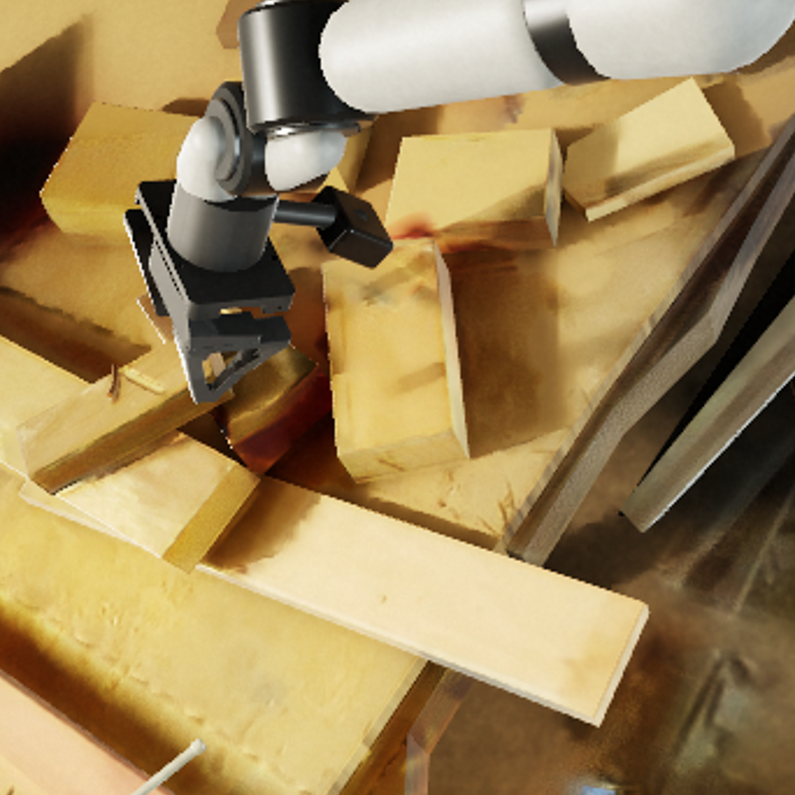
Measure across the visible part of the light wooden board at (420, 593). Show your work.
True size ≈ 7.6 cm
Opposite edges: (399, 648), (443, 535)
Size in the image = √((443 - 399)² + (648 - 535)²) = 121 px
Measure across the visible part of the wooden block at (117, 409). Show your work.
True size ≈ 5.1 cm
Opposite edges: (100, 378), (138, 448)
Size in the image = √((138 - 100)² + (448 - 378)²) = 80 px
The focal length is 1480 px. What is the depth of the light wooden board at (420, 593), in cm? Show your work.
Depth = focal length × true size / size in the image = 1480 × 7.6 / 121 = 93.0 cm
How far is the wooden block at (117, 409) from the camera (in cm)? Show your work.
Depth = focal length × true size / size in the image = 1480 × 5.1 / 80 = 94.3 cm
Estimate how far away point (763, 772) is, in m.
1.60
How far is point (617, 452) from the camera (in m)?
1.82
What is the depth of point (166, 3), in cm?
123.5
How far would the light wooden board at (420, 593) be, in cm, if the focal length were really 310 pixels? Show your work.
Depth = focal length × true size / size in the image = 310 × 7.6 / 121 = 19.5 cm
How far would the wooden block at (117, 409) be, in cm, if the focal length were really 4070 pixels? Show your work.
Depth = focal length × true size / size in the image = 4070 × 5.1 / 80 = 259.5 cm
